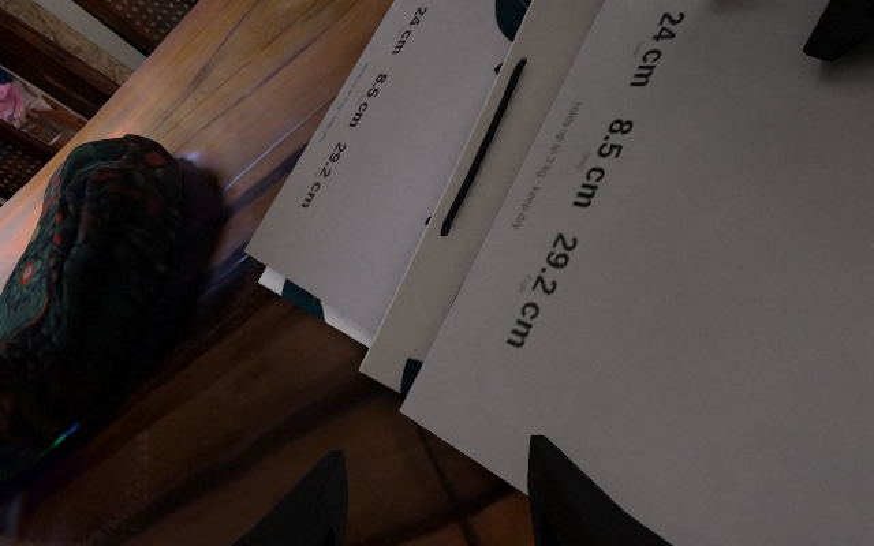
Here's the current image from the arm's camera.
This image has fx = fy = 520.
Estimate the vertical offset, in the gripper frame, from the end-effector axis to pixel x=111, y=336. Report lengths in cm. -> 9.9 centimetres down
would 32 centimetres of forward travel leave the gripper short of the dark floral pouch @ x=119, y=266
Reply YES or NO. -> NO
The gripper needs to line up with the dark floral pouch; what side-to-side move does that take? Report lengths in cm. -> 22.1 centimetres to the left
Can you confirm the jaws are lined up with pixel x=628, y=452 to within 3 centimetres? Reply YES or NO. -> NO
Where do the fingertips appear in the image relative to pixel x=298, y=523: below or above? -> Above
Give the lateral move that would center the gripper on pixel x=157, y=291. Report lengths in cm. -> 20.9 centimetres to the left
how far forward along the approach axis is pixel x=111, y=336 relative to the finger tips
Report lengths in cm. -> Roughly 22.2 centimetres
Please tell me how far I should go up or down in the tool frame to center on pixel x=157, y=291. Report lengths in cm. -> 8.6 centimetres down
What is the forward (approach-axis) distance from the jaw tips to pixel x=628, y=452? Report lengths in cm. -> Roughly 3.7 centimetres
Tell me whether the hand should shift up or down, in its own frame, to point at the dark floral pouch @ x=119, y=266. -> Down
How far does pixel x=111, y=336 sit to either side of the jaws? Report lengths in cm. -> 22.2 centimetres to the left
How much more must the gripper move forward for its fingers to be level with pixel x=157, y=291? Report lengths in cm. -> Roughly 26.5 centimetres
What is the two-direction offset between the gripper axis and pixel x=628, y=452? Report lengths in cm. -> 5.8 centimetres to the right, 3.1 centimetres down
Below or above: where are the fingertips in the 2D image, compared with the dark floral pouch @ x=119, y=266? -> Below
